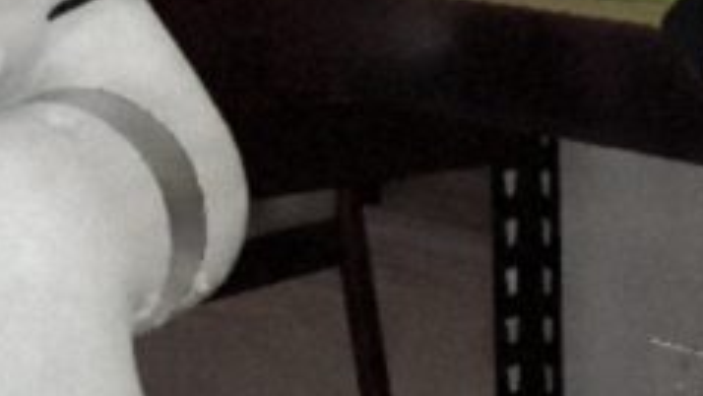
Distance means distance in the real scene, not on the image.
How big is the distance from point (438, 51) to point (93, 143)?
1.758ft

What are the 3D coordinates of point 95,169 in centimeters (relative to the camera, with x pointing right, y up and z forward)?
(-9.0, 1.0, 123.8)

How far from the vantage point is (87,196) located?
1.223 m

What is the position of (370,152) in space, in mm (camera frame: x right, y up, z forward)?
(13, 32, 2421)

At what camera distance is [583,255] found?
2.541 meters

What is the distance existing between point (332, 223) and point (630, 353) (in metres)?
0.504

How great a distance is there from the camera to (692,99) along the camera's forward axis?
1597 millimetres

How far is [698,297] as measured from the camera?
7.978 ft

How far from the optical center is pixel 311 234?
2.933 metres

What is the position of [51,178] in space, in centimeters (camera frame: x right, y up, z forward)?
(-10.4, 0.7, 121.6)

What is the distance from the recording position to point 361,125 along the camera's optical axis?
7.920ft

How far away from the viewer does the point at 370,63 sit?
1822 millimetres

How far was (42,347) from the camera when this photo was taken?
3.981 ft

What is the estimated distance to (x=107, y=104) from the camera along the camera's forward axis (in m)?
1.293
